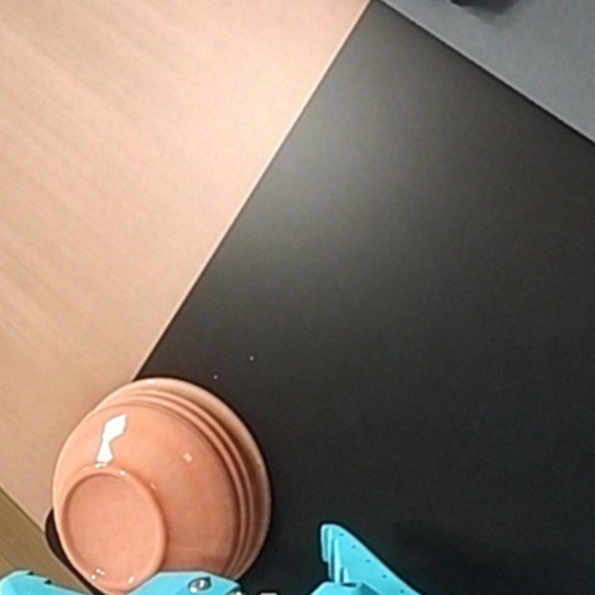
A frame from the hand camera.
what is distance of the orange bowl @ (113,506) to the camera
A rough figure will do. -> Its depth is about 0.23 metres.
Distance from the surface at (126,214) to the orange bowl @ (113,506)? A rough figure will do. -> Estimated: 0.13 metres.
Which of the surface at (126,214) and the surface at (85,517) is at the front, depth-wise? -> That's the surface at (85,517).
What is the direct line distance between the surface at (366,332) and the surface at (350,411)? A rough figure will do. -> I'd say 0.03 metres.
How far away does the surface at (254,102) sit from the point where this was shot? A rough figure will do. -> Close to 0.24 metres.
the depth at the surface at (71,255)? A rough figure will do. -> It's about 0.28 metres away.
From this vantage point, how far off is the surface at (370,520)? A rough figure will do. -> It's 0.24 metres away.
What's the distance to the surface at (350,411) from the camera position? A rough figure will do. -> Estimated at 0.24 metres.
